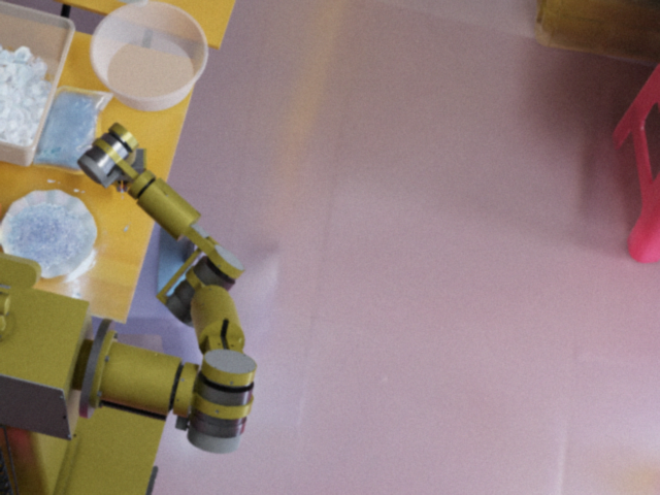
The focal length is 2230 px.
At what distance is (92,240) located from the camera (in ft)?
14.656

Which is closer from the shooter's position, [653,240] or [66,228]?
[66,228]

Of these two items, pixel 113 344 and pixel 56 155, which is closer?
pixel 113 344

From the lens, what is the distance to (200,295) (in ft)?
13.096

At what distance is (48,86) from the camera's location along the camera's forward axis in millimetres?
4586

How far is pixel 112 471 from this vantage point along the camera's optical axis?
4549 mm

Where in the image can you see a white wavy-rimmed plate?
(28,202)

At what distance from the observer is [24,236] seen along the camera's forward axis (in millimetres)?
4460

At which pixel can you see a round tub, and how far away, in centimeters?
[158,76], 463.7 centimeters

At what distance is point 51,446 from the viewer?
4315mm

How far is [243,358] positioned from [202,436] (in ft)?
0.496

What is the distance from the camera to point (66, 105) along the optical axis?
14.968ft

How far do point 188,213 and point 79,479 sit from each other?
0.746m

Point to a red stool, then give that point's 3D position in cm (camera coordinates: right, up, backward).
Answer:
(642, 239), at (70.2, 1.7, -501.1)

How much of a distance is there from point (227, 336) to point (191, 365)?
106 mm

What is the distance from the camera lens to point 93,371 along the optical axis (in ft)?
12.332

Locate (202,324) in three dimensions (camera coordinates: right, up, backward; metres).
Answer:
(-0.222, -0.134, -3.903)

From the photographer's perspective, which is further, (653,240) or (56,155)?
(653,240)

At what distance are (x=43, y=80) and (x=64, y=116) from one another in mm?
93

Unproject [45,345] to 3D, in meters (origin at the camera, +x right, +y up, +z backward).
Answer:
(-0.477, -0.165, -3.752)

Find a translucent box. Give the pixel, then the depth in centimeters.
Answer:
(39,27), 455.0 centimeters
